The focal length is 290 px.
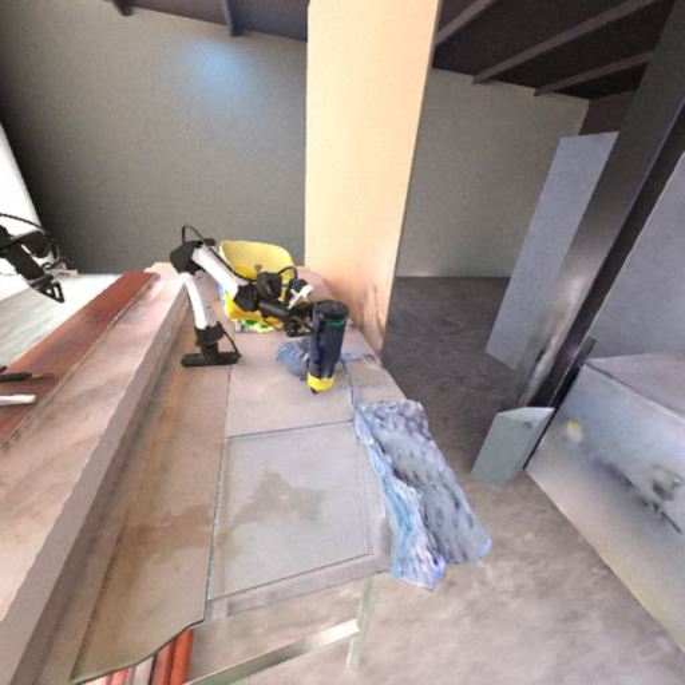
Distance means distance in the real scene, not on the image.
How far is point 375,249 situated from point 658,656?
76.39 inches

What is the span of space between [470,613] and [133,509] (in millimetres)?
1362

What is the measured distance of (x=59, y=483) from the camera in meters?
0.64

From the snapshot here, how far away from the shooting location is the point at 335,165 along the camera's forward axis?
1.80 meters

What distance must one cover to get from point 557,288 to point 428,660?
165.3cm

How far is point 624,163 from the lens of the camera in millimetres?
1130

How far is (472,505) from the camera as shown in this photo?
5.259 feet

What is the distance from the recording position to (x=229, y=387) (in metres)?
0.97

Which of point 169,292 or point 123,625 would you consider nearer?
point 123,625

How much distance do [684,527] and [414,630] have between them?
1.12 metres

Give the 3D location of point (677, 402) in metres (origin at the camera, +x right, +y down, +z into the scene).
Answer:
(1.350, 0.240, 1.157)

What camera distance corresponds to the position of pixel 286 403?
928 mm

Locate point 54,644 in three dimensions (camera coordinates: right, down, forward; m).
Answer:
(-0.431, 0.451, 0.429)

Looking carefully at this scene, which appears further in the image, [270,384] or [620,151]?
[620,151]

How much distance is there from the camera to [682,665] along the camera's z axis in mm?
1090

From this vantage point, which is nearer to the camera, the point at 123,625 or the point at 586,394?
the point at 123,625

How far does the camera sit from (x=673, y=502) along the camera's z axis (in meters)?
1.14
